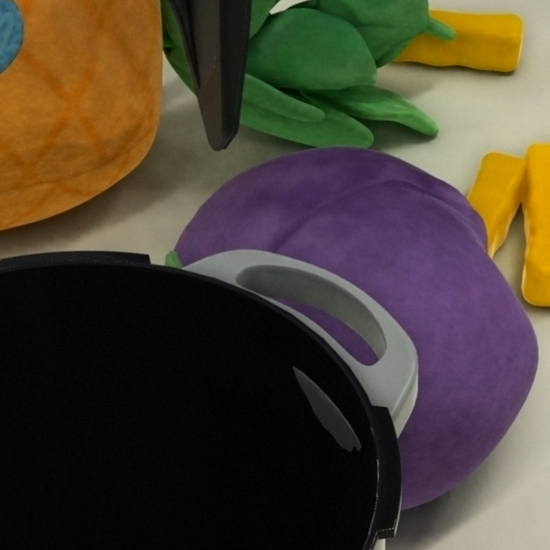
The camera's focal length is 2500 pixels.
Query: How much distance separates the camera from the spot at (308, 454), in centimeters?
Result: ~45.5 centimetres
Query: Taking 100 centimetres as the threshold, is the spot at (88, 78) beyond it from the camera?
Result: nope
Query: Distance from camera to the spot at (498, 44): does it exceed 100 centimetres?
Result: nope
